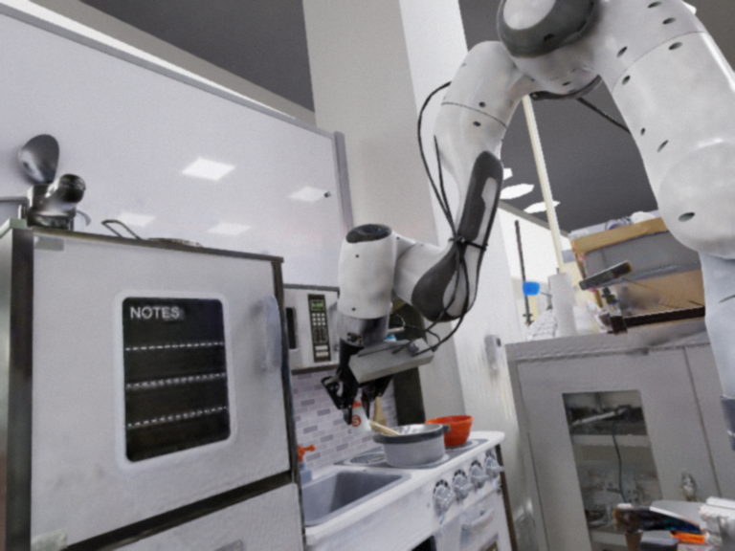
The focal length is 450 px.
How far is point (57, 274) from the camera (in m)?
0.431
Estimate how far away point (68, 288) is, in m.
0.435
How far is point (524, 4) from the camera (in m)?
0.553
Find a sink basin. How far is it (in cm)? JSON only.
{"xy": [328, 505], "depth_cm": 83.9}
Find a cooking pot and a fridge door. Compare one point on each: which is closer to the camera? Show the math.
Cooking pot: pixel (406, 447), depth ≈ 85.5 cm
Fridge door: pixel (143, 349), depth ≈ 47.5 cm
Depths: 47.5 < 85.5
Answer: fridge door
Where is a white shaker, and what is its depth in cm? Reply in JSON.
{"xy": [358, 412], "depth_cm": 80.4}
